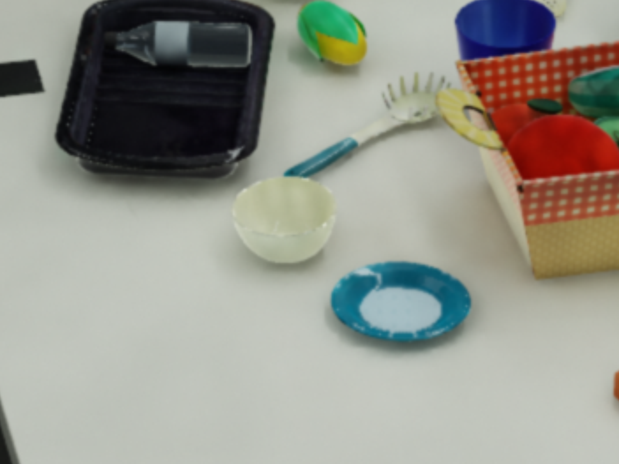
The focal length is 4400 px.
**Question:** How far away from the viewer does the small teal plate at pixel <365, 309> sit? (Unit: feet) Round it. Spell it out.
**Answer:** Eleven feet

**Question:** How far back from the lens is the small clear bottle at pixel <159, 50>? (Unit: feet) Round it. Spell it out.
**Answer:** Eleven feet

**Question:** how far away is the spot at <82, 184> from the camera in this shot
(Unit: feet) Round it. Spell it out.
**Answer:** Eleven feet

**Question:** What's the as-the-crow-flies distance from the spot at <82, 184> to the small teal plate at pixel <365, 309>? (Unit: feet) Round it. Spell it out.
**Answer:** One foot

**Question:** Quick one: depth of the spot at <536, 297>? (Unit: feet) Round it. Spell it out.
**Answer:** Eleven feet

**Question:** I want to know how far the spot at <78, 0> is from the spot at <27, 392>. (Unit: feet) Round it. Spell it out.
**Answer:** Two feet

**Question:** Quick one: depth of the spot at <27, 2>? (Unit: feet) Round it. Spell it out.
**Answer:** Twelve feet

